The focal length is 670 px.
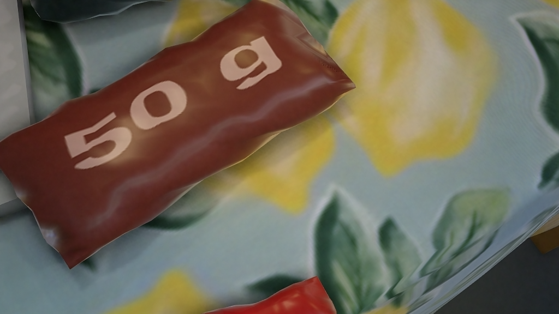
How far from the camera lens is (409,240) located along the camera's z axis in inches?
10.02

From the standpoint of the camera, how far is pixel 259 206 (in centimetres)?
25.3

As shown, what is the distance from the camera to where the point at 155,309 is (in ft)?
0.768

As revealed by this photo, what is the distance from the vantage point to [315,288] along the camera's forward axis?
23.2 cm

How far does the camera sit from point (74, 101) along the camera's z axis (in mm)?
234

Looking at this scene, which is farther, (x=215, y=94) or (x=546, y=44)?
(x=546, y=44)

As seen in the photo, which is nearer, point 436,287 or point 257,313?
point 257,313

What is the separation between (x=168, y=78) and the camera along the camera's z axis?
9.26 inches

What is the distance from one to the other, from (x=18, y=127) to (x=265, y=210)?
9.5cm

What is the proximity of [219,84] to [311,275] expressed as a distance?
0.077m

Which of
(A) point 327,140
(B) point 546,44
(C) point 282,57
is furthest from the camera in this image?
(B) point 546,44

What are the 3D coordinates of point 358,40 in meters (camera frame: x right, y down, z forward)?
(0.034, -0.050, 0.287)

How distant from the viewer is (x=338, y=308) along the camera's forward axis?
24.2cm

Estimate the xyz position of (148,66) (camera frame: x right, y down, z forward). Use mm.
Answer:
(-47, -33, 240)

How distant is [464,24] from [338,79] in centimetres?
7.8

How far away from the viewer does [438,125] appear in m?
0.276

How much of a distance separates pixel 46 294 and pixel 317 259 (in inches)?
3.82
